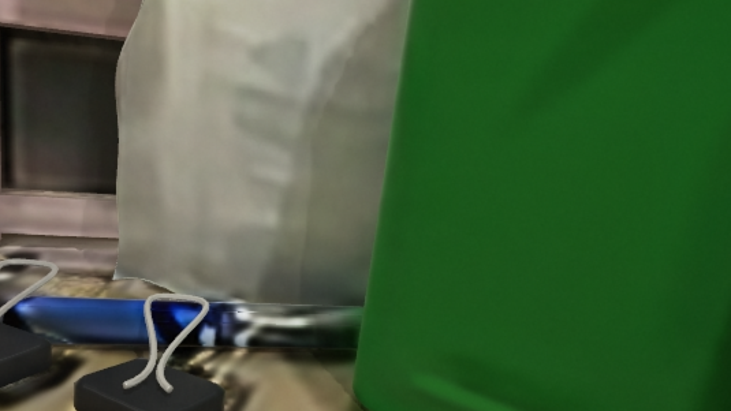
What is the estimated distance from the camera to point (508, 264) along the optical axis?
0.11m

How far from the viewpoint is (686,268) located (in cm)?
9.4

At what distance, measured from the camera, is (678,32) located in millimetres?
90

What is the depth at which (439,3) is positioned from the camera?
0.353ft

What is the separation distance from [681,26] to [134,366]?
110 mm

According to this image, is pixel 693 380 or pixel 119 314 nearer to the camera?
pixel 693 380

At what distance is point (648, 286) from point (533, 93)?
0.113ft

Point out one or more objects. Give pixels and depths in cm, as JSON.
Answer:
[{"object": "binder clip", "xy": [120, 392], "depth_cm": 11.2}]

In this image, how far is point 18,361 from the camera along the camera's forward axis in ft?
0.39

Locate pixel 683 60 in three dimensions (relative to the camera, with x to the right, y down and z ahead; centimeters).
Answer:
(4.5, -2.0, 9.1)

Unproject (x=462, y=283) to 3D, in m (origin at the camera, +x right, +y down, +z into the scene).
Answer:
(0.017, 0.014, 0.113)

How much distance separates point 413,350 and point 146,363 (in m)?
0.05

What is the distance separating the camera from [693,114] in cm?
9.1

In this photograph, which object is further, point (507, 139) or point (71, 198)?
point (71, 198)

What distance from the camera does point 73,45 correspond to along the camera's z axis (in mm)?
172

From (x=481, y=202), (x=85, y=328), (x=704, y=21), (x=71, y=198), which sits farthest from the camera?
(x=71, y=198)

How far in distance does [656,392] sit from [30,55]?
0.17m

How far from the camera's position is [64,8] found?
165mm
